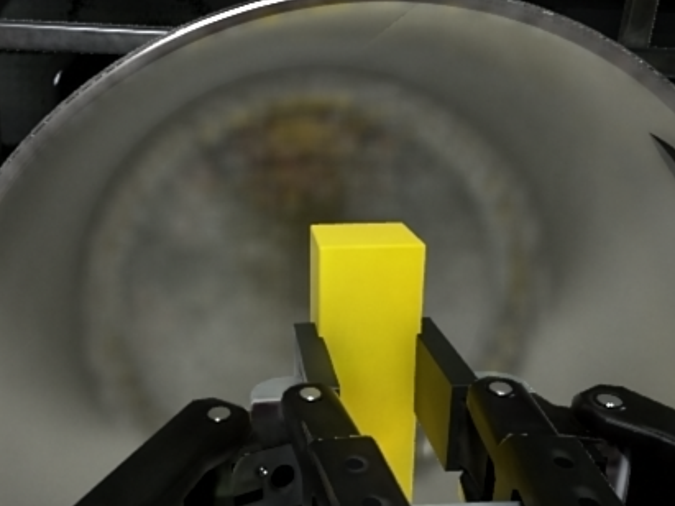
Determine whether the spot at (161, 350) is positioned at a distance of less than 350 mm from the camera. Yes.
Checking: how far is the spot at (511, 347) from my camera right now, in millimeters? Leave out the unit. 243
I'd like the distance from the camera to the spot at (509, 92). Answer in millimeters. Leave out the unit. 170
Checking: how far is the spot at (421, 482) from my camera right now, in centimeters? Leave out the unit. 24.4
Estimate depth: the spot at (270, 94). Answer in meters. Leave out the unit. 0.204
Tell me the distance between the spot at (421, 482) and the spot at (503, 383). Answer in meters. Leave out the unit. 0.130
